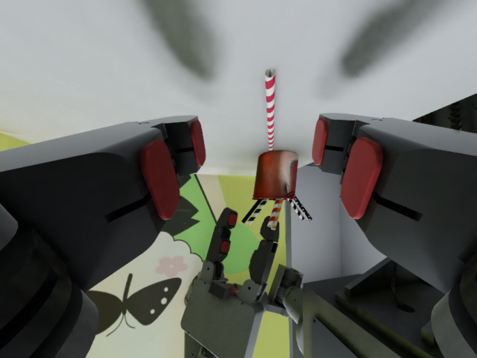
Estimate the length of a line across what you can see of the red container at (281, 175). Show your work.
Actual span: about 9.0 cm
Endpoints: (256, 174), (296, 176)
Apparent span = sqrt((296 - 256)^2 + (176 - 174)^2) = 40 px
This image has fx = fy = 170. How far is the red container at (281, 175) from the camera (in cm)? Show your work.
Distance from the camera = focal length * actual span / apparent span = 170 * 9.0 / 40 = 38.2 cm
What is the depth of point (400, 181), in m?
0.056
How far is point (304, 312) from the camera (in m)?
0.392
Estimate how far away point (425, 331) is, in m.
0.208
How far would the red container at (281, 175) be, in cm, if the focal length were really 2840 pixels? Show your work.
Distance from the camera = focal length * actual span / apparent span = 2840 * 9.0 / 40 = 639.0 cm
